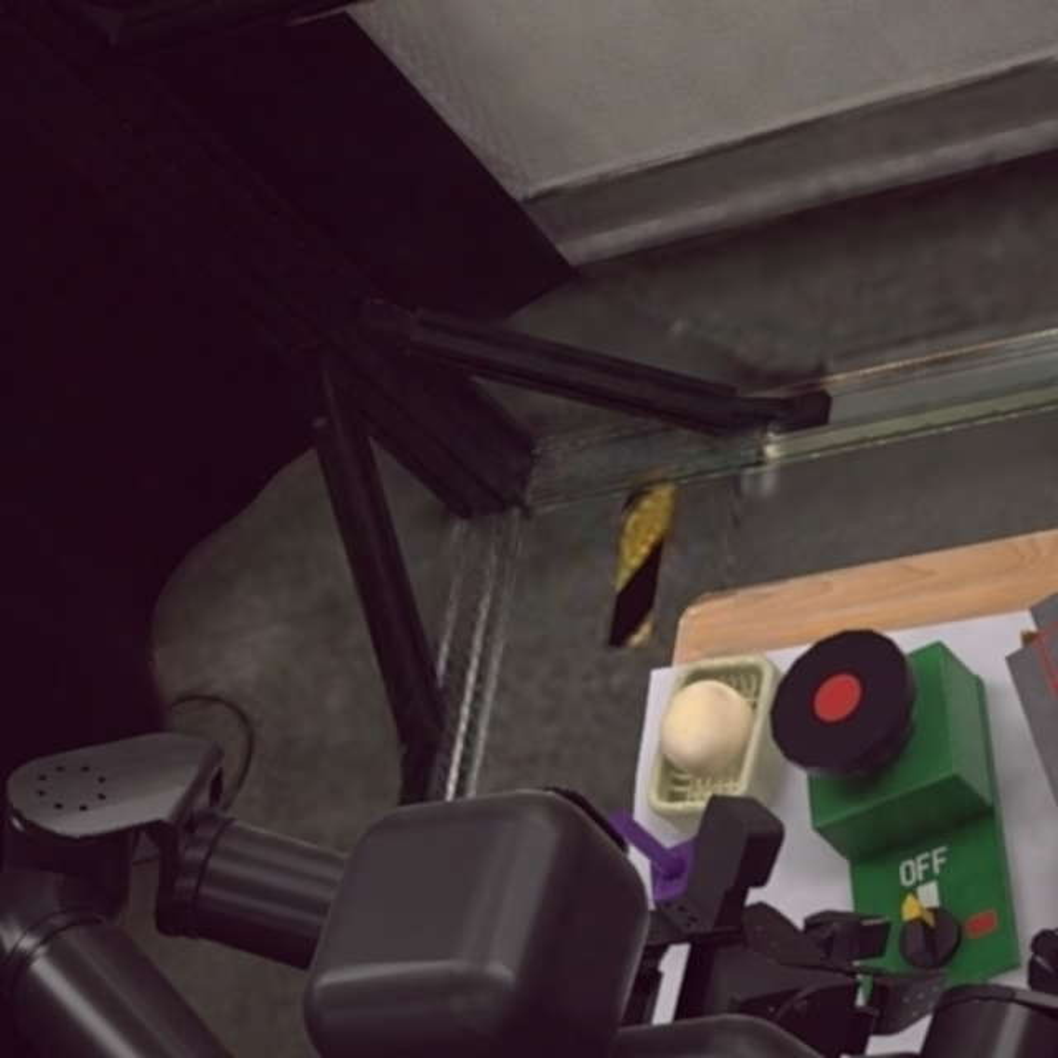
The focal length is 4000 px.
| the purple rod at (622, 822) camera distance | 2.7 m |
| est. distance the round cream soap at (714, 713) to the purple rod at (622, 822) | 0.1 m |
